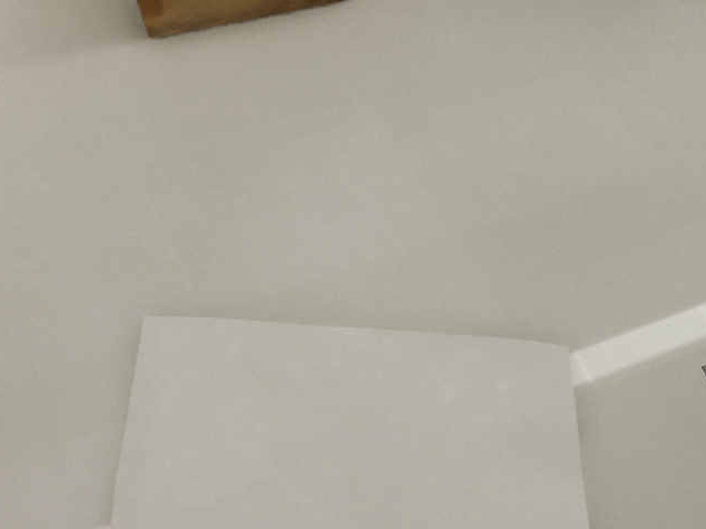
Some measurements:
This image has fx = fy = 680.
What is the direct line distance between the spot at (117, 375) and the spot at (115, 143)?
A: 1.4 inches
B: 3.2 inches
C: 2.1 inches
B
What is the direct line distance between the spot at (106, 416) and the spot at (346, 252)?
A: 7.1 inches
B: 3.3 inches
C: 1.5 inches
D: 15.5 inches
B
What is the direct line distance between the spot at (111, 369) and the spot at (211, 217)?
A: 8.1 inches
B: 2.2 inches
C: 3.4 inches
D: 5.2 inches
B
